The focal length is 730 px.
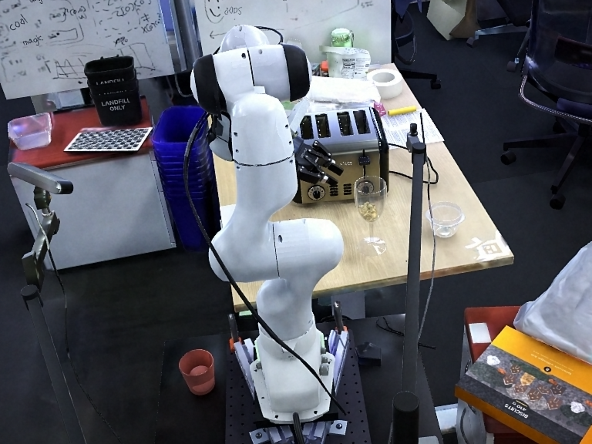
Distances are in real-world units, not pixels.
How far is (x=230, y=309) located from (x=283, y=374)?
1425 mm

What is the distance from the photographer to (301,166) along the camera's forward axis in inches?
70.83

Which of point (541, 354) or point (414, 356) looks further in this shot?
point (541, 354)

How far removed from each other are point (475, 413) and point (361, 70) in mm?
1241

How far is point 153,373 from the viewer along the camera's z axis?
2.66m

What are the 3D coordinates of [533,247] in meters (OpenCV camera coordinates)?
(0.979, 0.107, 3.031)

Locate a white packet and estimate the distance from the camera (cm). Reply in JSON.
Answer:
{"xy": [340, 88], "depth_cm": 243.6}

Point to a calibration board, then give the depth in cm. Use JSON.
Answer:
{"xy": [124, 141], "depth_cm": 284.6}

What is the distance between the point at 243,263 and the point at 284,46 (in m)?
0.40

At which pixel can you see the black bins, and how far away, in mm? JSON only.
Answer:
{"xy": [110, 96], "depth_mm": 2868}

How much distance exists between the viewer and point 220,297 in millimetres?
2948

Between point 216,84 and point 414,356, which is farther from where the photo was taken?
point 216,84

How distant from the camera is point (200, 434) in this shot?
157.7cm

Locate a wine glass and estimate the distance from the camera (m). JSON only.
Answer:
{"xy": [367, 203], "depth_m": 1.833}

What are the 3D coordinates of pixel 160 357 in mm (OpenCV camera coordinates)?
(-502, 502, 2723)

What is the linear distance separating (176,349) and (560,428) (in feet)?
2.96

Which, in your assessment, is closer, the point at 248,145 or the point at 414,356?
the point at 414,356

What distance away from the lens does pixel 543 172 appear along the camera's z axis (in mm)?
3440

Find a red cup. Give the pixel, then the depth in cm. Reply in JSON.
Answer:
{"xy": [185, 367], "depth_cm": 165.9}

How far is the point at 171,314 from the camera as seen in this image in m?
2.90

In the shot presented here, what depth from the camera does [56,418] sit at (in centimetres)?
254.1

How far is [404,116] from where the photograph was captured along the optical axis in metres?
2.49
